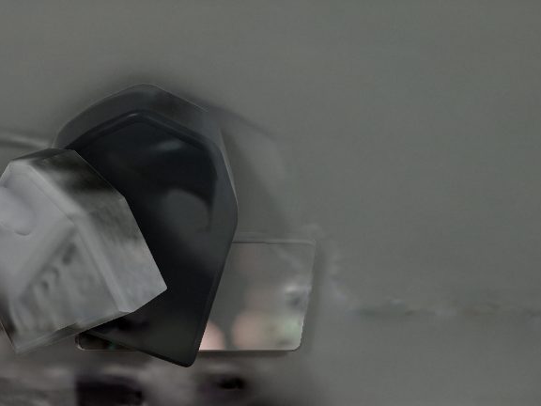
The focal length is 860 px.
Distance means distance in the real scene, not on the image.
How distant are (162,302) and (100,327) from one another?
0.020 m

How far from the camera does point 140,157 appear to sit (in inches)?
9.15

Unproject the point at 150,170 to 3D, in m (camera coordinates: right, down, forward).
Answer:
(-0.033, -0.009, 0.234)

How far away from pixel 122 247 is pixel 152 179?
3.7 centimetres

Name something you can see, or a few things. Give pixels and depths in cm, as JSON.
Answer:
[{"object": "white power adapter", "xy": [92, 260], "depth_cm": 19.6}]

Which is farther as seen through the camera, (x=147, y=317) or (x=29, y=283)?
(x=147, y=317)

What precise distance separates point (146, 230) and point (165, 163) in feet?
0.069

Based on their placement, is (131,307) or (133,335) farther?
(133,335)

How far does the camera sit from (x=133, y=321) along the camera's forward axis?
0.254 metres

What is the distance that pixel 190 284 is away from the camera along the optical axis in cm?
25.1

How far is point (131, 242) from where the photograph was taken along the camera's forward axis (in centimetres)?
20.6

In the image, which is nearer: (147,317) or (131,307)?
(131,307)

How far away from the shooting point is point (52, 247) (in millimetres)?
201

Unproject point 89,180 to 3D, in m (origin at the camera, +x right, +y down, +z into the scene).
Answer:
(-0.045, -0.005, 0.210)

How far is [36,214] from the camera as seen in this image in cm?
20.2

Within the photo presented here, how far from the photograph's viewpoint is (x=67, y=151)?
0.215 meters

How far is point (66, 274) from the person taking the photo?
7.87 inches
